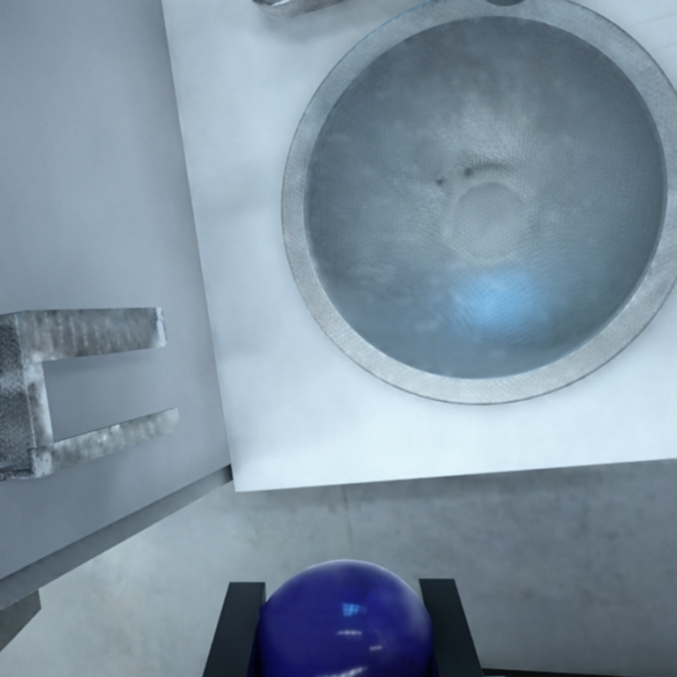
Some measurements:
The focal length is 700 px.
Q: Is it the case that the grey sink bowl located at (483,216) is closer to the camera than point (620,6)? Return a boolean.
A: false
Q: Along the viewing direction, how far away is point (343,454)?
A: 30.5 centimeters
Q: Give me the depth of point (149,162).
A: 29.1 centimeters
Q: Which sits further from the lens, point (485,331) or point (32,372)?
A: point (485,331)
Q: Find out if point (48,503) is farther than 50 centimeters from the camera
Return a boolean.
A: false
